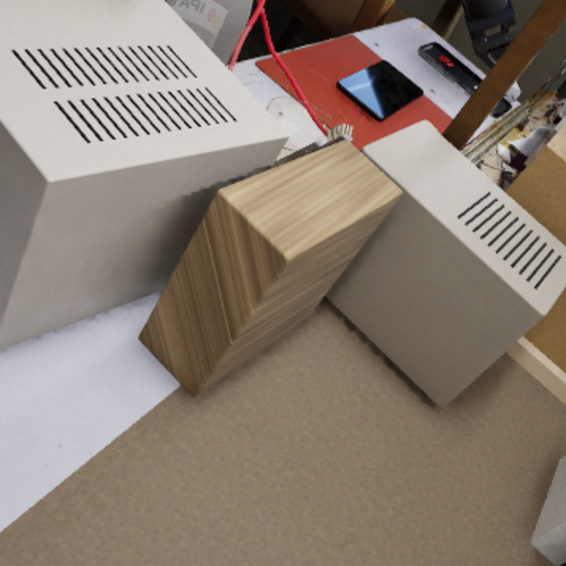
Question: The wooden block at (203, 308) is how far from the camera? Reply in plain English.
Answer: 18.1 inches, roughly.

Question: Distance from the black phone case at (463, 81) to the wooden block at (203, 308)? Reply in plain English.
Answer: Around 33.3 inches, point to point.

Question: Any idea how far the smartphone at (374, 99) is from the point at (24, 286)? Reply in plain English.
Answer: That's roughly 24.4 inches.

